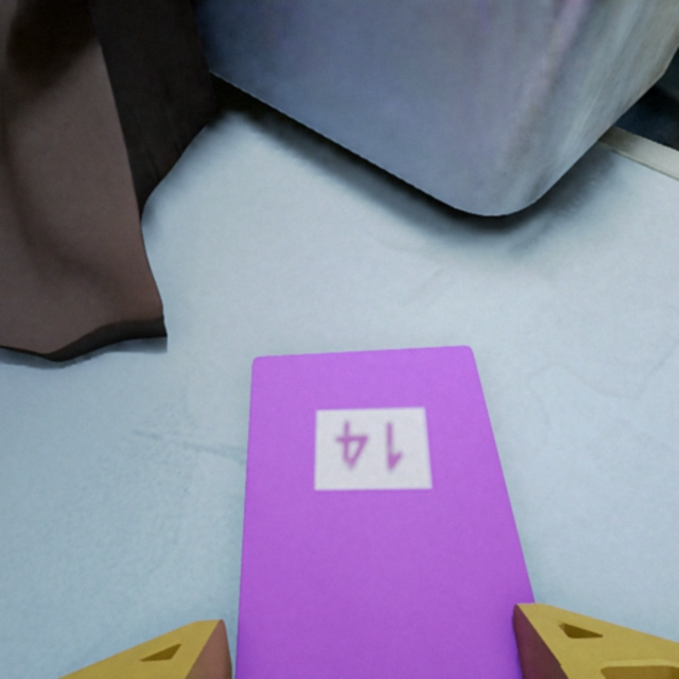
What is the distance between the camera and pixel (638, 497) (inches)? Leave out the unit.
4.4

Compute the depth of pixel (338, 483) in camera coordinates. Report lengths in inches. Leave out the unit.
3.9

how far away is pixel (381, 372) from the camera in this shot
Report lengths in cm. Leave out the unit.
11.2

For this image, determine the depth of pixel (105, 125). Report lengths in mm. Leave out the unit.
111

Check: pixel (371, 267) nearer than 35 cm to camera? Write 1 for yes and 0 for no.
1

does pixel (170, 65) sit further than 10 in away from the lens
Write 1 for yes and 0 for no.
0

